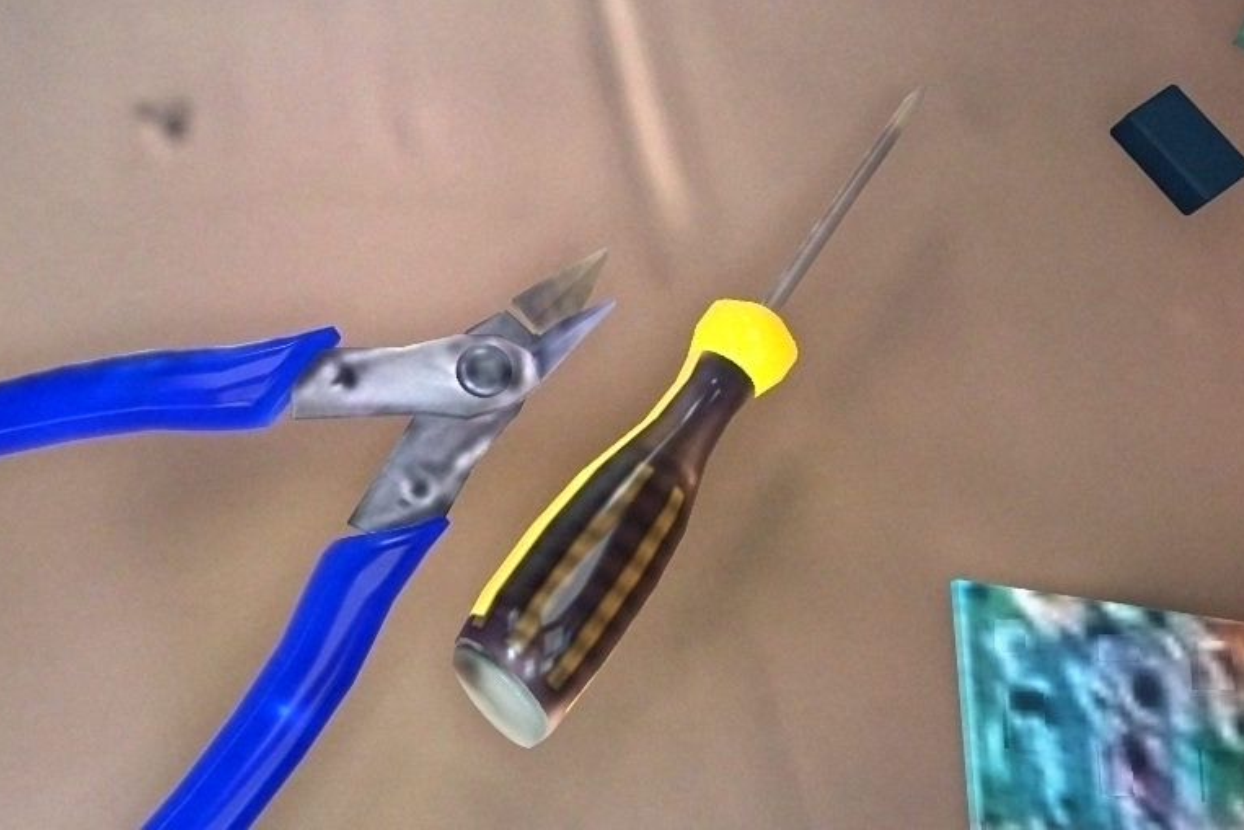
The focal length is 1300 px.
Weighing the small dark blue block against the blue handled pliers for camera distance, the nearer is the blue handled pliers.
The physical length of the small dark blue block comes to roughly 2.0 centimeters.
